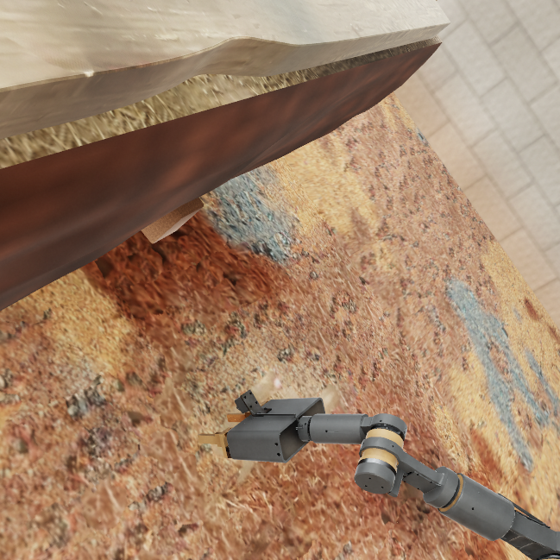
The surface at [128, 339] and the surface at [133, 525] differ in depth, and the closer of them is the surface at [133, 525].
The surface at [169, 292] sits 191 centimeters from the camera.
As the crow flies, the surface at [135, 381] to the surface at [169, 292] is 34 centimeters.
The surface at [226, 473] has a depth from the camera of 167 centimeters.
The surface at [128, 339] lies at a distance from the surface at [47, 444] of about 38 centimeters.
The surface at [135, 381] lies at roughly 164 centimeters from the camera.
